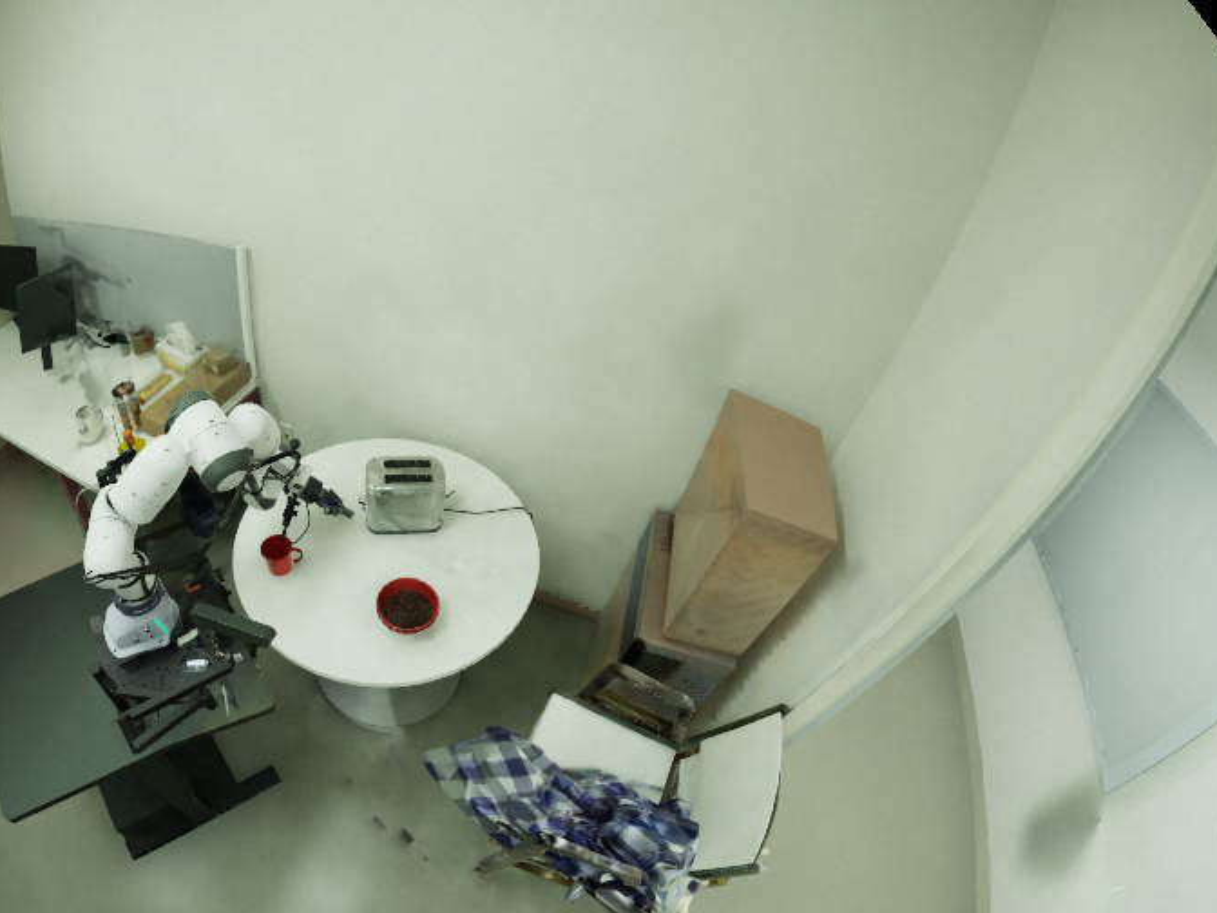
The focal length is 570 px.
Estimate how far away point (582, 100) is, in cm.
112.8
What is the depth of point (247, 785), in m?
1.68
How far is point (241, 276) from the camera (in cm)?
168.7
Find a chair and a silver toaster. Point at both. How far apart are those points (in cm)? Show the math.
Chair: pixel (727, 808), depth ≈ 123.9 cm
Silver toaster: pixel (419, 488), depth ≈ 153.7 cm
Difference in the image plane ≈ 112.8 cm
Depth difference = 153.7 - 123.9 = 29.8 cm
Distance = √(difference in the image plane² + depth difference²) = √(112.8² + 29.8²) = 116.7 cm
